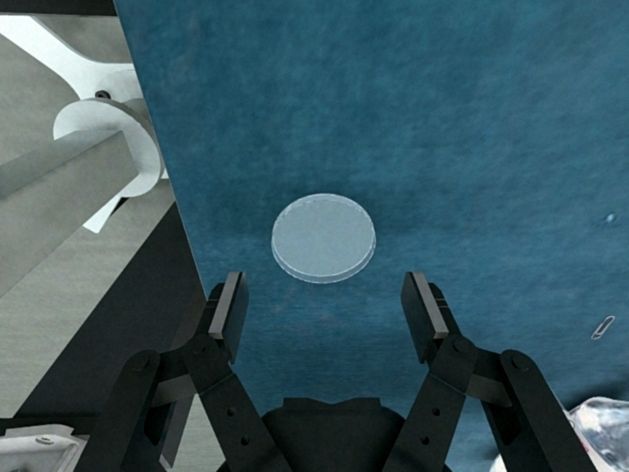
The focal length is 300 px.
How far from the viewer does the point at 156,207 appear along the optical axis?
1010 mm

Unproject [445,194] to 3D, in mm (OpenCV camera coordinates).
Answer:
(73, -23, 166)

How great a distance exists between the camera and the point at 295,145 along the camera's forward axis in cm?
14.8

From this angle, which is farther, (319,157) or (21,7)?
(21,7)

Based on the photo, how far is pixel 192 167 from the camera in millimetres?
154

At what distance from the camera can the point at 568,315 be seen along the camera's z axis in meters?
0.229

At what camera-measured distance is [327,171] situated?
157 mm

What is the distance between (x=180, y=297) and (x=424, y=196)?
42.8 centimetres

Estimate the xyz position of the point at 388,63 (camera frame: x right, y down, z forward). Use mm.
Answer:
(32, -74, 128)

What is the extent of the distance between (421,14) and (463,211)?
101mm

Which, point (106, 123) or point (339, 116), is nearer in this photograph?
point (339, 116)

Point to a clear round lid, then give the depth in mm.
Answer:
(324,236), 179 mm

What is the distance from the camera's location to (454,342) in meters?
0.108

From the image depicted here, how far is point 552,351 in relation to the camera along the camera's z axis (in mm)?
256

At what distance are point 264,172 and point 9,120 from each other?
3.663 feet

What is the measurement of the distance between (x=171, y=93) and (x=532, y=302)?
0.267 m

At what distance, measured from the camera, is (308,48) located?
125mm

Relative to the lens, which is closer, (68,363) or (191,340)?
(191,340)
